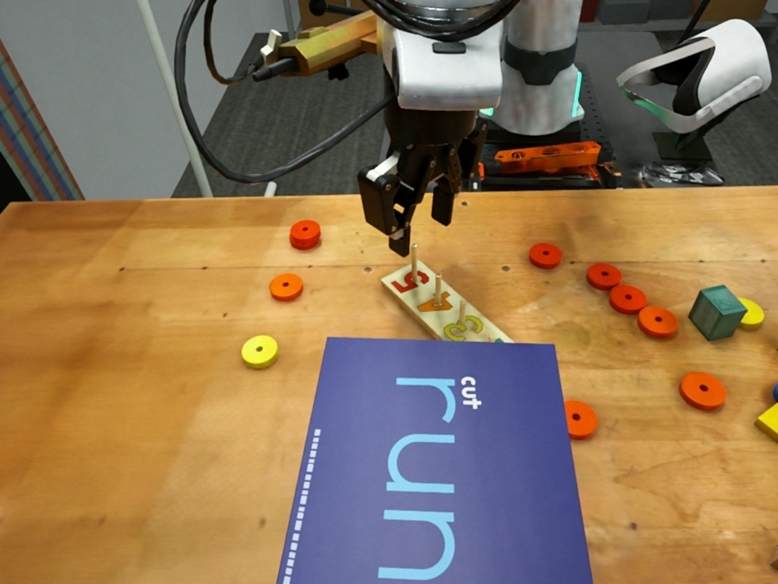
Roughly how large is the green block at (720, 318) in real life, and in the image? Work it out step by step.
Actual size ~ 5.1 cm
Endpoints: (698, 294), (734, 332)
Size in pixels = sqrt((734 - 698)**2 + (332 - 294)**2) = 52 px
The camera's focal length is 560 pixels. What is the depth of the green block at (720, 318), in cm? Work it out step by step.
Depth = focal length * actual size / size in pixels = 560 * 5.1 / 52 = 54.9 cm
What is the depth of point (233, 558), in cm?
43.2
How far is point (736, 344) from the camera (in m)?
0.553
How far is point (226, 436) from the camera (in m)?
0.507
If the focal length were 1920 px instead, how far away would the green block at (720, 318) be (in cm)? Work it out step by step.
Depth = focal length * actual size / size in pixels = 1920 * 5.1 / 52 = 188.3 cm
